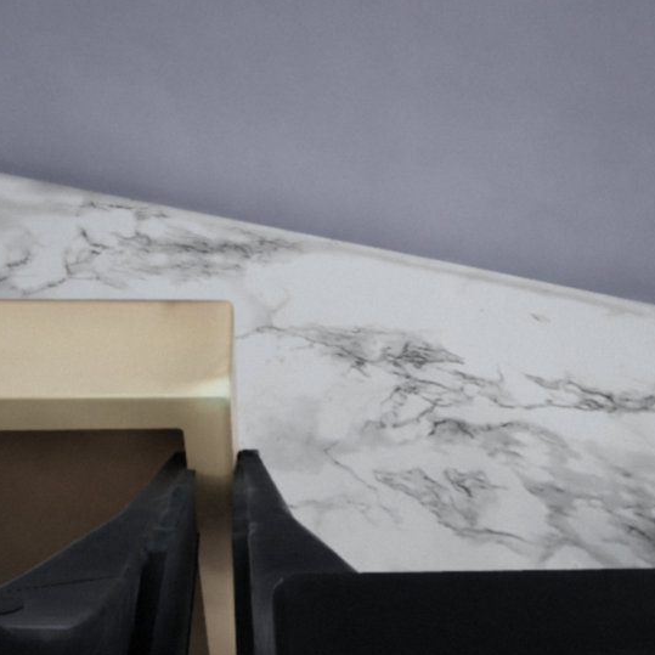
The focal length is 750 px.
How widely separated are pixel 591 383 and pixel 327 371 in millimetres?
168

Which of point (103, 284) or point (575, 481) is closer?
point (575, 481)

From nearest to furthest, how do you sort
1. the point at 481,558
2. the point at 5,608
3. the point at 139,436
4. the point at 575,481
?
1. the point at 5,608
2. the point at 139,436
3. the point at 481,558
4. the point at 575,481

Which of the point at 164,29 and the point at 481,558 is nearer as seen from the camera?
the point at 481,558

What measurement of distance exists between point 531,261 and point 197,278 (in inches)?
9.21

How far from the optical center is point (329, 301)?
0.517m

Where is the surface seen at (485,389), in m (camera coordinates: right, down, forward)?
(0.100, 0.039, 0.480)

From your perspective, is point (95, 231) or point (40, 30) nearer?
point (40, 30)

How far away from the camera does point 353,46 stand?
1.401 ft

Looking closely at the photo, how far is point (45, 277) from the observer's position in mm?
520

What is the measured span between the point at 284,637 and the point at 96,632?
0.043 m

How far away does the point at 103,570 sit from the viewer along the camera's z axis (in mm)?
84

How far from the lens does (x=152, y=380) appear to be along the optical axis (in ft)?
0.390

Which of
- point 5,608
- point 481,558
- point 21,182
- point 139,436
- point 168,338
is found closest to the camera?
point 5,608

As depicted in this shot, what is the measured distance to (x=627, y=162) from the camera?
0.448m

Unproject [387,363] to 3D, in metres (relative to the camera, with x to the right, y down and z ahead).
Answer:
(0.038, 0.024, 0.488)

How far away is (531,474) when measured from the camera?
0.446 metres

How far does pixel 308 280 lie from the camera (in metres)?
0.528

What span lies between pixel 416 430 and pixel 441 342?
70 millimetres

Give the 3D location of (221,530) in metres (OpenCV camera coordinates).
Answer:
(-0.020, 0.039, 0.144)

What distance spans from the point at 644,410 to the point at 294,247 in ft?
0.841

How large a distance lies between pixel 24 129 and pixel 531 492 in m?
0.427

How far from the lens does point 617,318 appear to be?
1.697 ft
